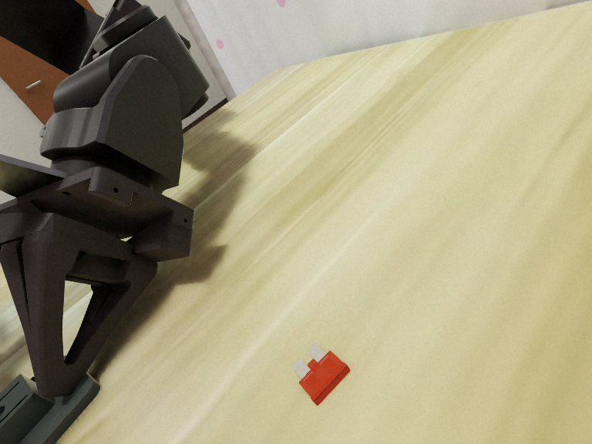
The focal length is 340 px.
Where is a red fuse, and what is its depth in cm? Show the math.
Position in the image: (326, 380)
Edge pixels: (302, 387), (335, 354)
Apparent size = sqrt((335 - 302)^2 + (387 - 354)^2) = 47 px
Physical size ≈ 1.7 cm
Distance from the camera = focal length * physical size / apparent size = 340 * 1.7 / 47 = 12.3 cm
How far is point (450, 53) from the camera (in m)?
0.328
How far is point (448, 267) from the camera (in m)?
0.147
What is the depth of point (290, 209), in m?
0.235
